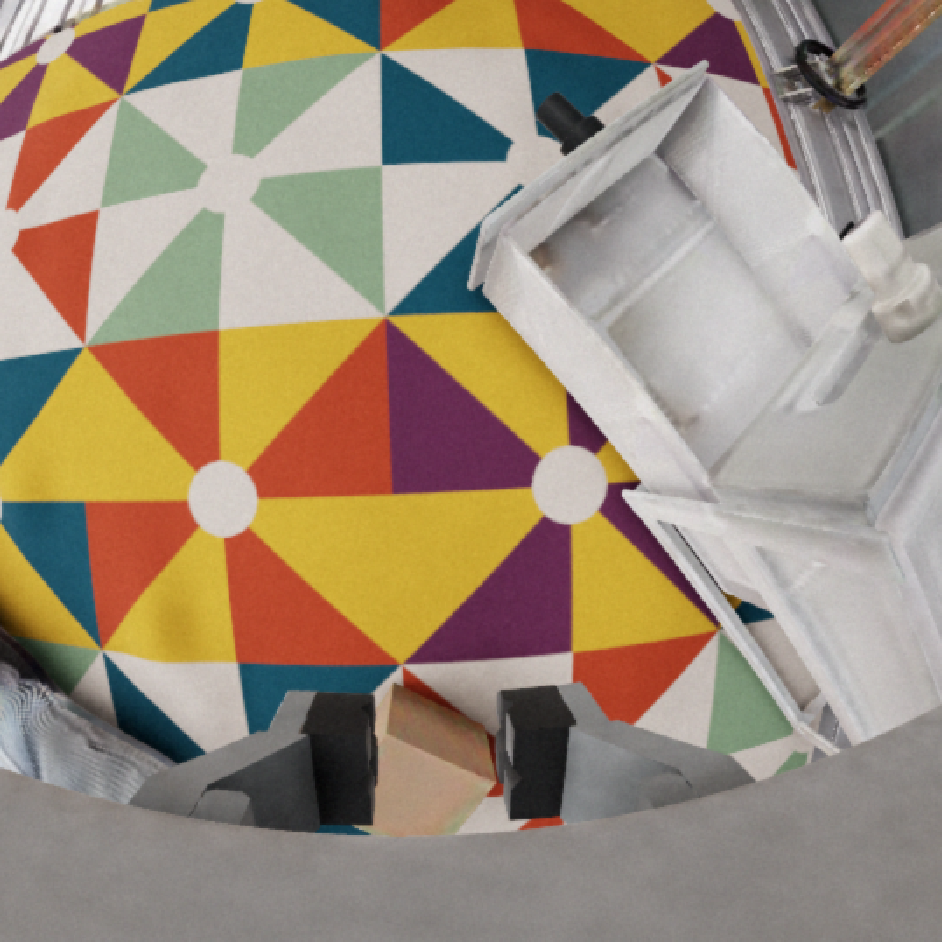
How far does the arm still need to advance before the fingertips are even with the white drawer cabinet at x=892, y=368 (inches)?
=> 1.1 inches.
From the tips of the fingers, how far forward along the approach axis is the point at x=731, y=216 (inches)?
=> 6.7 inches.
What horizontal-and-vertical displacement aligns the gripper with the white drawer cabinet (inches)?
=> 5.5 inches to the right; 2.8 inches up.
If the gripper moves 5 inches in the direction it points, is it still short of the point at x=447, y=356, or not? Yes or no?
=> Yes.
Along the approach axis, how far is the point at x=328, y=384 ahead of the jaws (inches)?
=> 7.8 inches.
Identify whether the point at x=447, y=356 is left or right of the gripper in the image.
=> Right.
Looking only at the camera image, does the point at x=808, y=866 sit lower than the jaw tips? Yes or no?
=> Yes.
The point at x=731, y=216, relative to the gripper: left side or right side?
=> Right.
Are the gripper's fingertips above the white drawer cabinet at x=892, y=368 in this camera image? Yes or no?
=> No.
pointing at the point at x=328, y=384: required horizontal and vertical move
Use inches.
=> 2.0 inches to the left; 3.1 inches up.
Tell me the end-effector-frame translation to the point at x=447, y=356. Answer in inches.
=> 0.5 inches to the right; 3.7 inches up; 7.7 inches forward.
